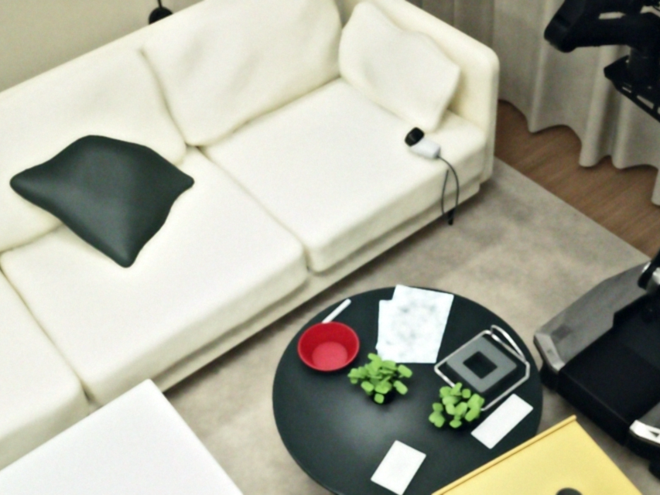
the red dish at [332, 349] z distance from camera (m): 2.4
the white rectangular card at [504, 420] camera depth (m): 2.2
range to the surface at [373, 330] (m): 2.5
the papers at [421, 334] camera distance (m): 2.4
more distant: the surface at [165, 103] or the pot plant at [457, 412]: surface at [165, 103]
